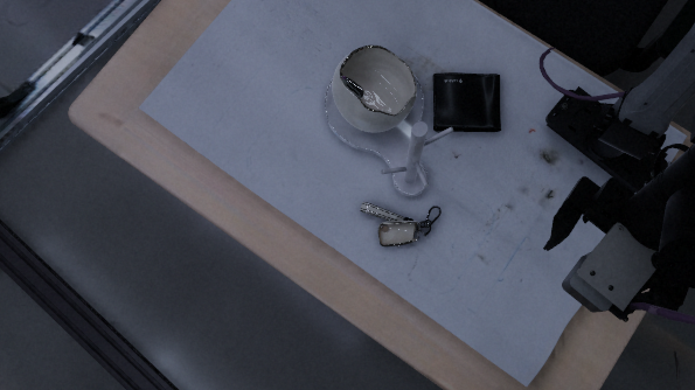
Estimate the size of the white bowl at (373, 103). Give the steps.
Actual span ≈ 13.1 cm
Opposite edges: (343, 58), (404, 119)
Apparent span = √((404 − 343)² + (119 − 58)²) = 86 px
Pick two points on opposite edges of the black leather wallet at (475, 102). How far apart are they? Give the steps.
Actual span ≈ 11.1 cm
Opposite edges: (433, 102), (499, 102)
Apparent span = 499 − 433 = 66 px
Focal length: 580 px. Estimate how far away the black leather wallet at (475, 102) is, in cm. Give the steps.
Distance from the camera = focal length × actual span ÷ apparent span = 580 × 11.1 ÷ 66 = 97.5 cm
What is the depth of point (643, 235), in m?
0.526
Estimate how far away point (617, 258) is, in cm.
52.1
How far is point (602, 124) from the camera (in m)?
0.830
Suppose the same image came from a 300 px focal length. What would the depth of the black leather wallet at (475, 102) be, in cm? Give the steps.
Distance from the camera = focal length × actual span ÷ apparent span = 300 × 11.1 ÷ 66 = 50.5 cm
